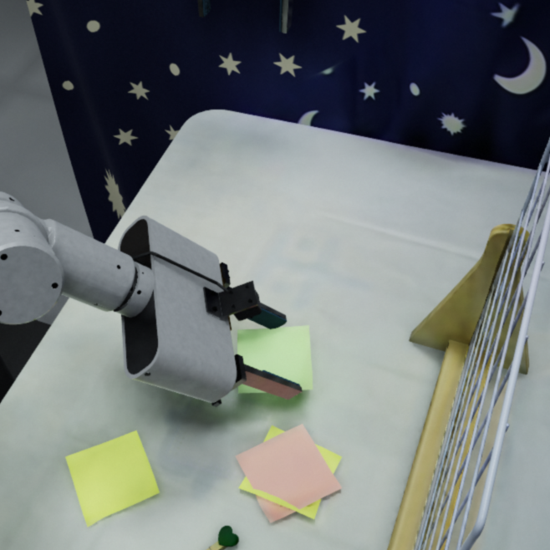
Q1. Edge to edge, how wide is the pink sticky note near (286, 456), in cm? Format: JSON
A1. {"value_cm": 7.5}

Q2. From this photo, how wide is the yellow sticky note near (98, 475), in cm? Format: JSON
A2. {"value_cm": 7.6}

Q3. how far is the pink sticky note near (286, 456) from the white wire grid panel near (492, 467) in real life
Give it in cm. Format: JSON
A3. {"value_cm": 42.3}

